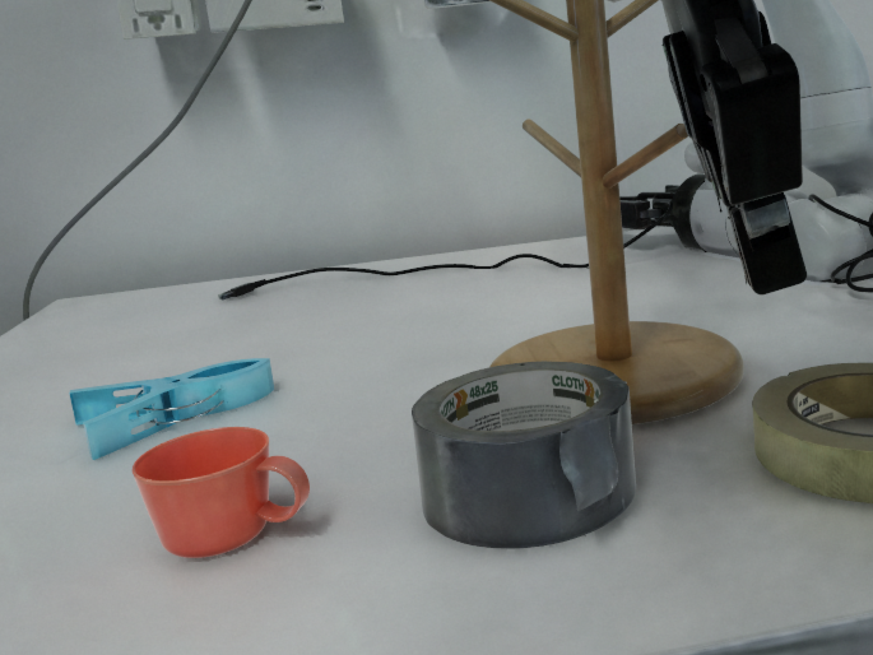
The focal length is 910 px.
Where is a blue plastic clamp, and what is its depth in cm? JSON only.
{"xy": [180, 391], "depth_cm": 57.3}
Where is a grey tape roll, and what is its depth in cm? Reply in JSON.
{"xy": [537, 465], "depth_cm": 38.3}
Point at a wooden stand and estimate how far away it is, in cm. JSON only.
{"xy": [651, 365], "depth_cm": 56.1}
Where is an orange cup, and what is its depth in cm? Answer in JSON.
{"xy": [213, 506], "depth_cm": 39.3}
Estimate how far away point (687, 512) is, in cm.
40.8
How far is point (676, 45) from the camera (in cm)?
33.1
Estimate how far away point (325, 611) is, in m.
0.357
